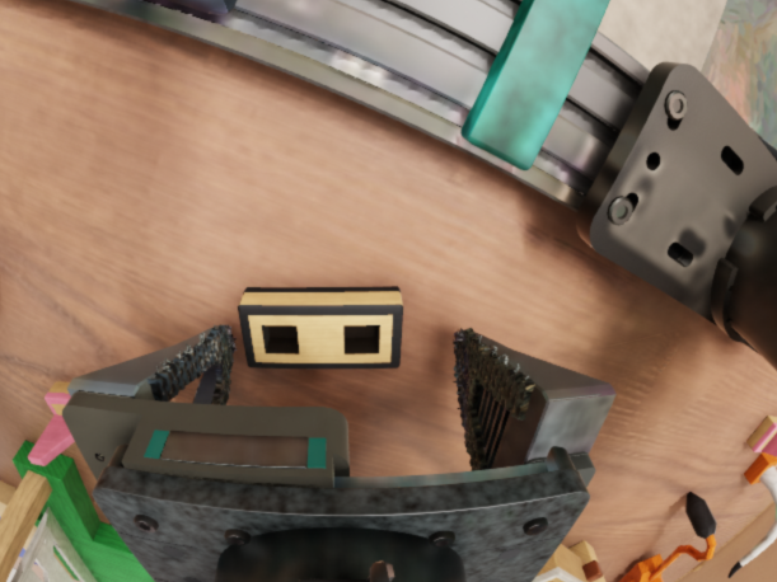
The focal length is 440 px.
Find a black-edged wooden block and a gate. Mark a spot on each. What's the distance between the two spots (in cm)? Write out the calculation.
Black-edged wooden block: pixel (266, 323), depth ≈ 16.6 cm
Gate: pixel (48, 564), depth ≈ 20.6 cm
Gap in the image plane ≈ 28.3 cm
Depth gap = 20.6 - 16.6 = 4.0 cm
Straight-line distance = sqrt(gap in the image plane^2 + depth gap^2) = sqrt(28.3^2 + 4.0^2) = 28.6 cm
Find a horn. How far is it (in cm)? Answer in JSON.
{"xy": [757, 472], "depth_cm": 25.3}
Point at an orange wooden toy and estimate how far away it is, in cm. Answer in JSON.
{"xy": [644, 577], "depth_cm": 29.8}
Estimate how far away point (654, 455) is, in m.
0.236
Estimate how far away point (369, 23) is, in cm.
12.0
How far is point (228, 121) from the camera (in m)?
0.151
